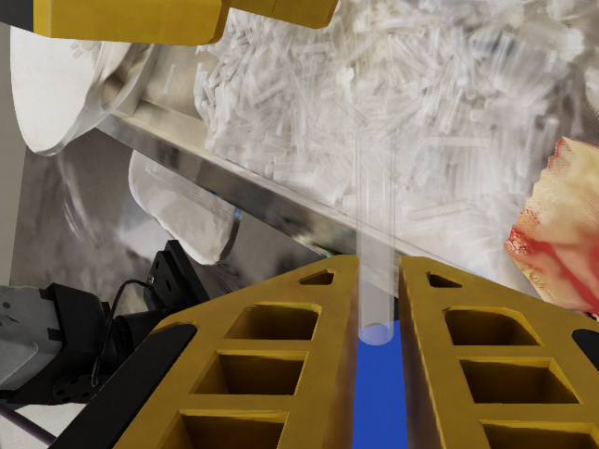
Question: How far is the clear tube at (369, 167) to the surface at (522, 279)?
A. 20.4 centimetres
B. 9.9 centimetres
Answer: A

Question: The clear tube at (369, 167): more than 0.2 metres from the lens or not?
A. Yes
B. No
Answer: B

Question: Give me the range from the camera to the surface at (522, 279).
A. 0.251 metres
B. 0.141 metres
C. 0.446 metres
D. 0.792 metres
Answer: A

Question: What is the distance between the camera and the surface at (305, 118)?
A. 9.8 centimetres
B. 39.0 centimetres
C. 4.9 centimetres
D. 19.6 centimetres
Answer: B

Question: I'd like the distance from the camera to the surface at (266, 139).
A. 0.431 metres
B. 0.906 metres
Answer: A

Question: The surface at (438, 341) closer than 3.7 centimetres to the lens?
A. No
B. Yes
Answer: A

